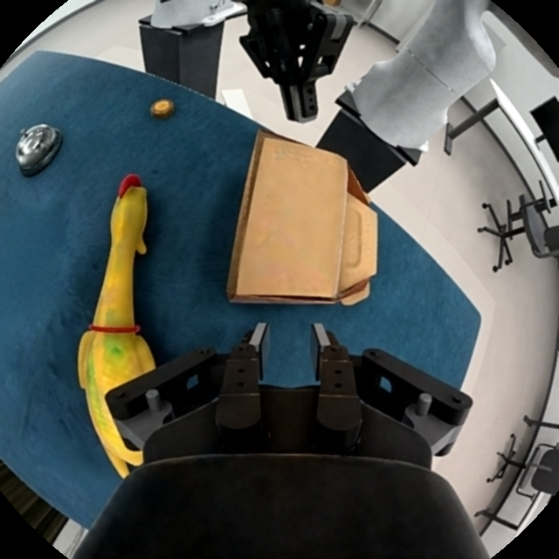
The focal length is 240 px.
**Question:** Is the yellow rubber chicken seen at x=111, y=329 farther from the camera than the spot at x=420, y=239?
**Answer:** Nope

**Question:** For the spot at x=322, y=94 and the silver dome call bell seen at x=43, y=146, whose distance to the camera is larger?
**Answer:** The spot at x=322, y=94

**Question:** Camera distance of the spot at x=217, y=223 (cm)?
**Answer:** 23.5 cm

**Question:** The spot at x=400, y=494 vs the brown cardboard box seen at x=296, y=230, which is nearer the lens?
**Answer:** The spot at x=400, y=494

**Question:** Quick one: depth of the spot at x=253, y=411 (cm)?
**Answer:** 5.7 cm

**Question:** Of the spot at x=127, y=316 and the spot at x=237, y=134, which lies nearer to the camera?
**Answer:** The spot at x=127, y=316

